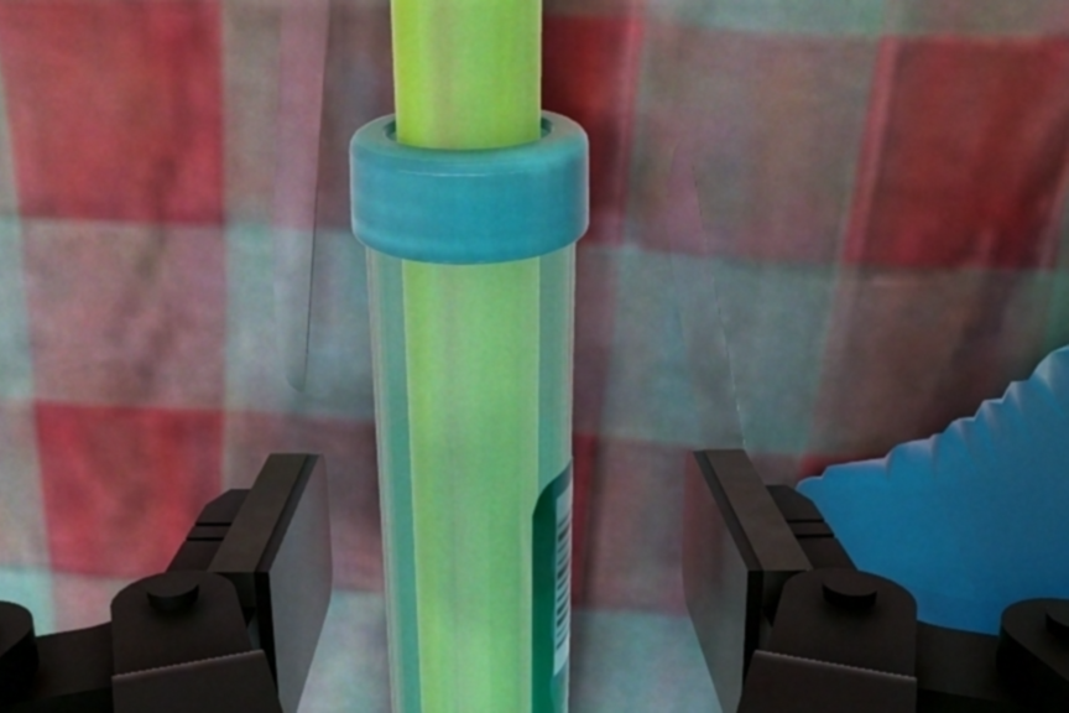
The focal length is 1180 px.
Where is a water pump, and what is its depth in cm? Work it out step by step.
Location: (493, 483)
Endpoints: (372, 356), (572, 356)
Apparent size = 572 − 372 = 200 px
True size ≈ 2.5 cm
Depth = focal length × true size / apparent size = 1180 × 2.5 / 200 = 14.8 cm
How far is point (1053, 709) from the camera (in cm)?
9.9
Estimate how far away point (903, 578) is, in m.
0.161
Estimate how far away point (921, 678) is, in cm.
10.7
